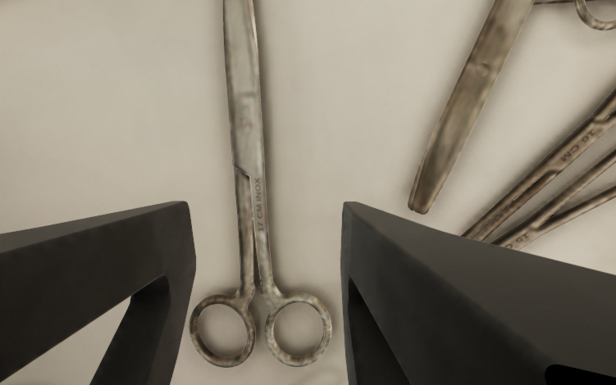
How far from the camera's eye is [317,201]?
0.158 metres

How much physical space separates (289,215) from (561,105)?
0.104 meters

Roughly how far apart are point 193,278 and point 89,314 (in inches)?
1.37

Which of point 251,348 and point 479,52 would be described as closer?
point 479,52

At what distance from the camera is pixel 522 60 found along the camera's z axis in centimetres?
14.6

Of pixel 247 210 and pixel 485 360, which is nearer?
pixel 485 360

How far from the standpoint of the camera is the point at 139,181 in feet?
0.528

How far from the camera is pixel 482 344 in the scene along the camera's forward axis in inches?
0.76

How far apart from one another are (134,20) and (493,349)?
16.5 cm

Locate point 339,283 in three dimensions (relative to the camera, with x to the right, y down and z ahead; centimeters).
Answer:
(1.2, 3.5, 16.3)

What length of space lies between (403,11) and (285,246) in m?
0.094

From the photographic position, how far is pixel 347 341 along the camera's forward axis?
66 millimetres

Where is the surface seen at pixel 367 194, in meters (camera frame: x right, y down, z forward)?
(0.022, 0.001, 0.157)

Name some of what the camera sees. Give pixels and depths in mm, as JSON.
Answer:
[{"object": "steel scissors", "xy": [248, 94], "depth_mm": 148}, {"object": "long steel forceps", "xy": [540, 225], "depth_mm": 151}]

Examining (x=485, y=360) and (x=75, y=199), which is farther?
(x=75, y=199)

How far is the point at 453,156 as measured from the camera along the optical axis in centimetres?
14.6

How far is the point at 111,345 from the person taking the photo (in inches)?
2.38

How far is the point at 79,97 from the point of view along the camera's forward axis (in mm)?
157
